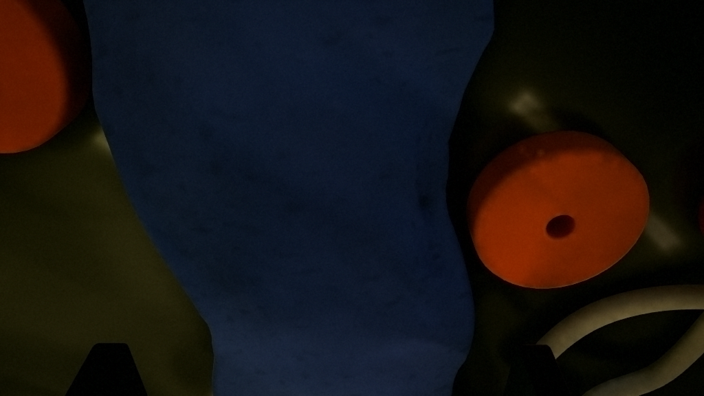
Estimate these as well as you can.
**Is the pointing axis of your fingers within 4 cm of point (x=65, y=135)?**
nope

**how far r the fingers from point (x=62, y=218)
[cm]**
7.0

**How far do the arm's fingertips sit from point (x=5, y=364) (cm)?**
10.3

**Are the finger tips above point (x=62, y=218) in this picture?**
nope

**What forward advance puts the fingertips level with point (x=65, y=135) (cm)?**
1.1

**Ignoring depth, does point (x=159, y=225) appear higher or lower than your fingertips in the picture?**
higher

